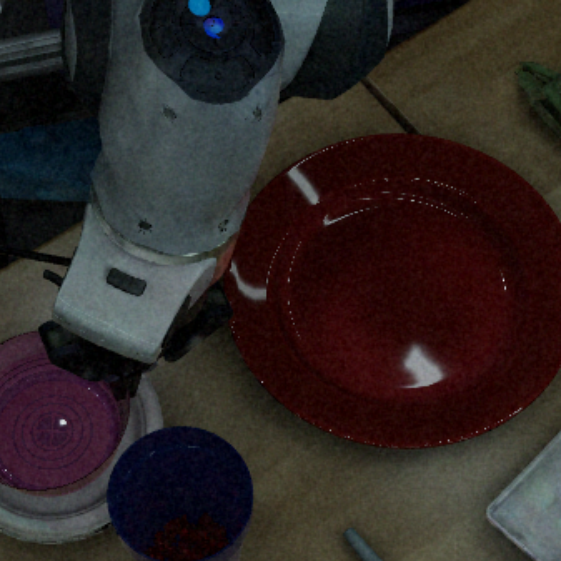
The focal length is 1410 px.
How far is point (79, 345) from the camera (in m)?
0.877
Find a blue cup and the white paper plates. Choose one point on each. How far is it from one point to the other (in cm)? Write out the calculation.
Blue cup: pixel (157, 468), depth ~ 90.3 cm
White paper plates: pixel (2, 523), depth ~ 97.5 cm
Offset across the image ~ 11.6 cm
Depth offset = 97.5 - 90.3 = 7.2 cm
Distance = sqrt(offset across the image**2 + depth offset**2) = sqrt(11.6**2 + 7.2**2) = 13.7 cm
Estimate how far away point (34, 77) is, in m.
1.329
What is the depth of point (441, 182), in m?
1.073
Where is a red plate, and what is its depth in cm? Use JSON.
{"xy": [423, 232], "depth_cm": 107.1}
